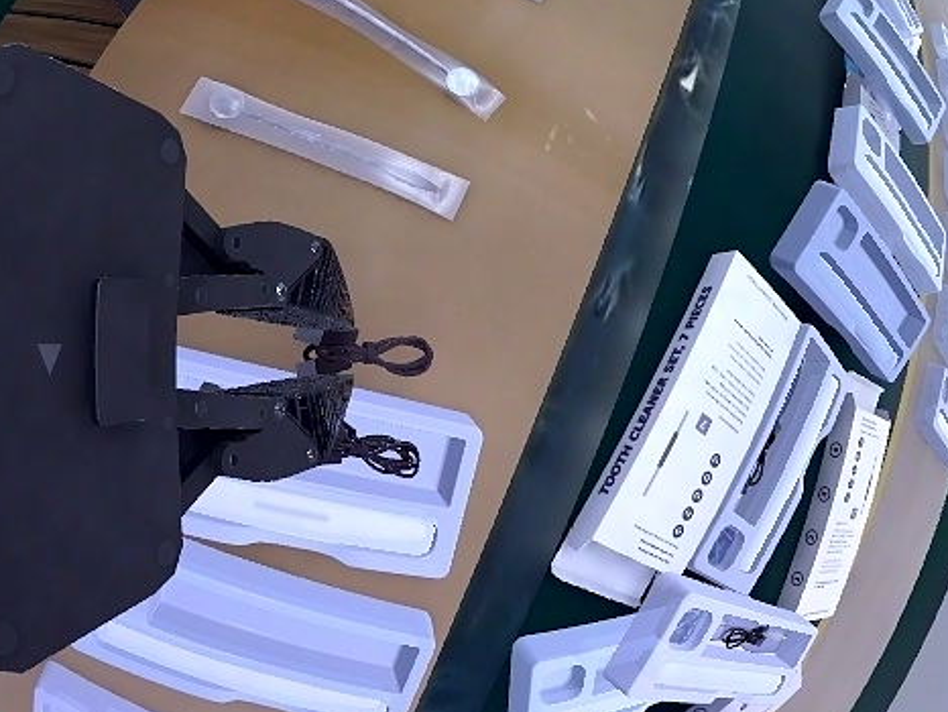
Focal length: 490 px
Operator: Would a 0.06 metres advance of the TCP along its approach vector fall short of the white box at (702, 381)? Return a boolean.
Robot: true
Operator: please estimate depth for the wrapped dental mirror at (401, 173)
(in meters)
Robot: 0.25
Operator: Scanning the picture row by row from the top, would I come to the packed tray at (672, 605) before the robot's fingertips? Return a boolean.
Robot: false
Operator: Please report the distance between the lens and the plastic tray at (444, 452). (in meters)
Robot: 0.30
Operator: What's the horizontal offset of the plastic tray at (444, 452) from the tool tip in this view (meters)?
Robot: right by 0.02
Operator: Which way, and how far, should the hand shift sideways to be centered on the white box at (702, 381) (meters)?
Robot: right by 0.19
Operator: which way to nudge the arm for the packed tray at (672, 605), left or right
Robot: right
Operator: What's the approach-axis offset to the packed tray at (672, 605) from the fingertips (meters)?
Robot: 0.12
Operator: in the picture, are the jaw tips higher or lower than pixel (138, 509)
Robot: higher
